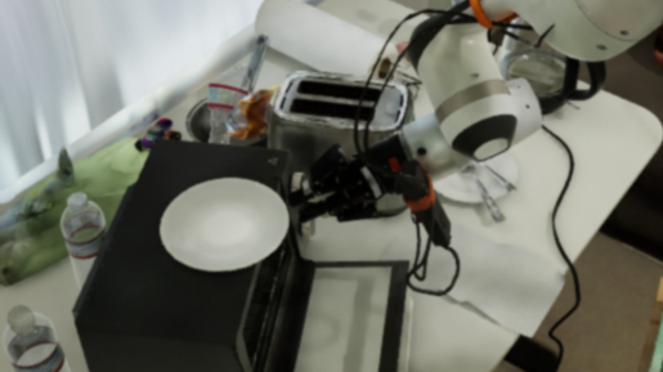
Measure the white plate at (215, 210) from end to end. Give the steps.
Physical size ~ 17.1 cm
Opposite edges: (161, 237), (288, 212)
Apparent size = sqrt((288 - 161)**2 + (237 - 212)**2) = 129 px
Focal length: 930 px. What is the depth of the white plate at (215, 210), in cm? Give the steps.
Depth = focal length * physical size / apparent size = 930 * 17.1 / 129 = 123.3 cm
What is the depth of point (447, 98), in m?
1.121
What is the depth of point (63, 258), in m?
1.473
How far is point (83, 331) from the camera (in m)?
1.141
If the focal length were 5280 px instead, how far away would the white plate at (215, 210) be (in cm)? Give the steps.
Depth = focal length * physical size / apparent size = 5280 * 17.1 / 129 = 699.9 cm
